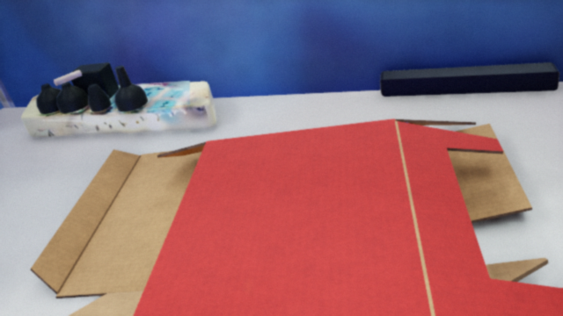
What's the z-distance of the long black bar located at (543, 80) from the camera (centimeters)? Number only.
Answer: 53.5
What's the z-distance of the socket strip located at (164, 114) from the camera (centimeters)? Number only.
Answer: 61.5
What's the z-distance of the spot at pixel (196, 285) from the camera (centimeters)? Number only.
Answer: 29.9
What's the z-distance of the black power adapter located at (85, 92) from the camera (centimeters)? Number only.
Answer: 66.4
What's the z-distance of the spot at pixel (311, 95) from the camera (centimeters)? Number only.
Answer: 64.2
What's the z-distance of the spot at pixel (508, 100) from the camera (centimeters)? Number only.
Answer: 54.0
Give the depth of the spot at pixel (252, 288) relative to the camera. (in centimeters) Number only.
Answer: 28.9
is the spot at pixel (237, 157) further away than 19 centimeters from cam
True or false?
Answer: true
